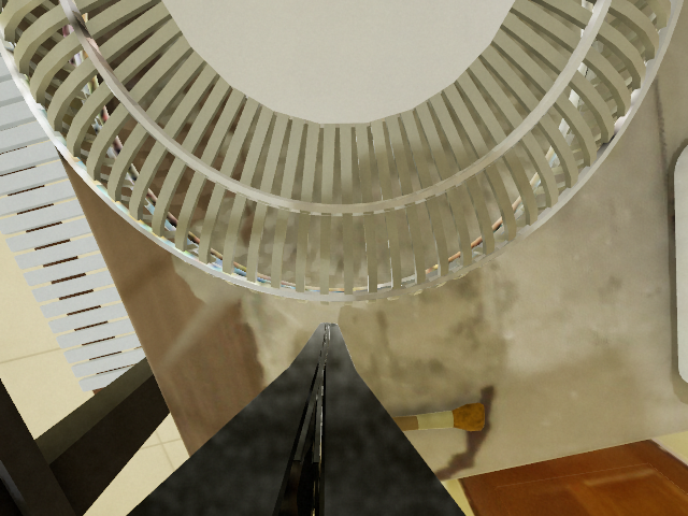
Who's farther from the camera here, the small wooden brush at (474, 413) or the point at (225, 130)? The small wooden brush at (474, 413) is further.
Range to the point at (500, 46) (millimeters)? Maybe 58 millimeters.
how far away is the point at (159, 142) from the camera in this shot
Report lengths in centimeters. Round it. It's roughly 6 centimeters from the lens.
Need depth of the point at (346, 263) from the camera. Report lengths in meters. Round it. The point at (346, 263) sits about 0.07 meters away.
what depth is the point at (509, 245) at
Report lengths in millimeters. Looks like 78 millimeters.
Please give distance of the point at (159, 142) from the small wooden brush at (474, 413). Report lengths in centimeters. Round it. ~17 centimeters
